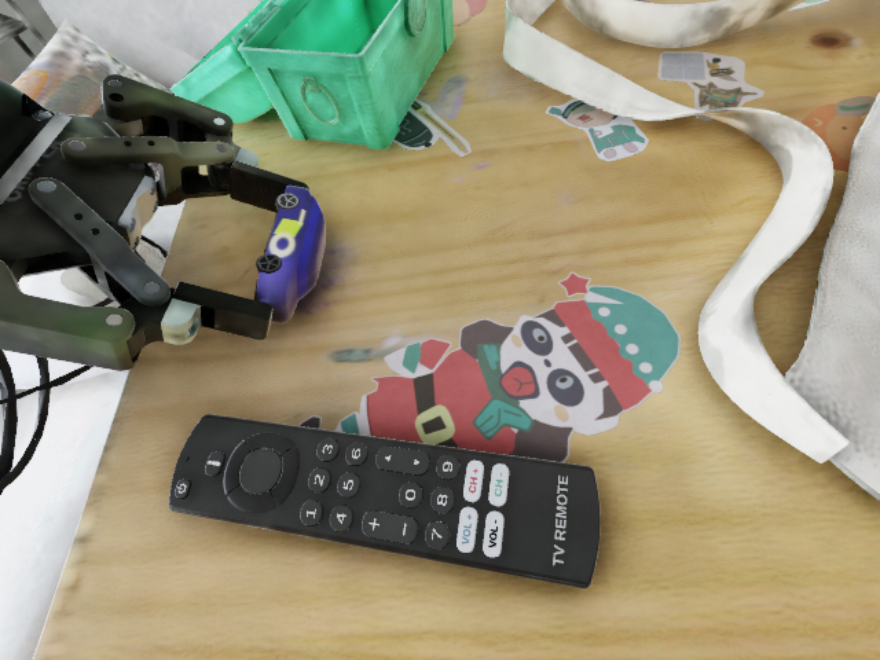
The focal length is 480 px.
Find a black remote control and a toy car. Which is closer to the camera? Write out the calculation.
Black remote control: pixel (480, 490), depth ~ 16.1 cm
Toy car: pixel (293, 239), depth ~ 21.8 cm
Compare the depths: 16.1 < 21.8
Closer: black remote control
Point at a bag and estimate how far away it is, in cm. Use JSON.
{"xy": [844, 312], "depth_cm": 17.6}
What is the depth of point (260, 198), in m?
0.251
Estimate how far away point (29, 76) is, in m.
1.128
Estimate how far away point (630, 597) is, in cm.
15.4
